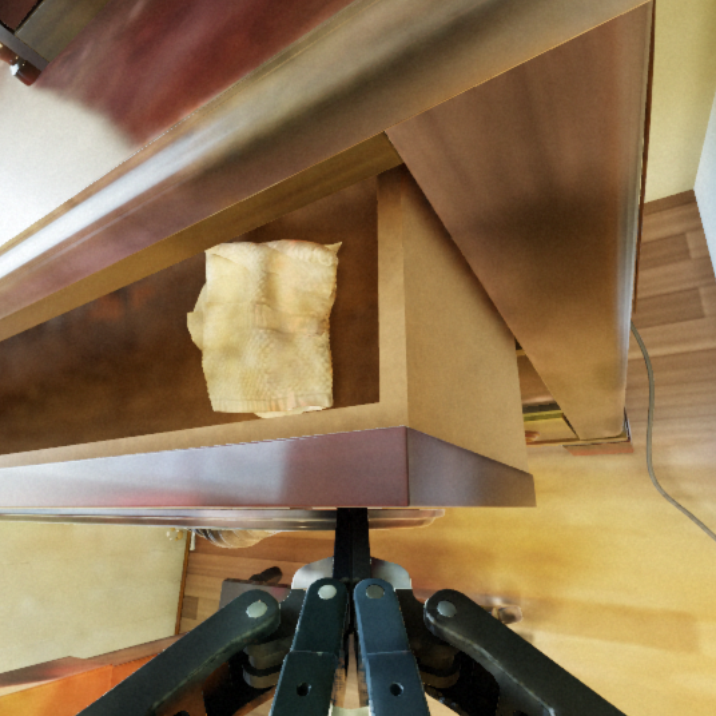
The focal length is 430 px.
Input: What's the z-distance of the white cloth @ (271, 293) from the camera? Give it in centimetres. Leave out the unit.
Output: 33.6
Input: What's the z-distance of point (139, 191) from the camera? Give it in centimetres. Leave out the unit.
Output: 12.2
Input: What's the z-distance of point (294, 534) from the camera? Give it in centimetres. Leave out the unit.
Output: 105.1
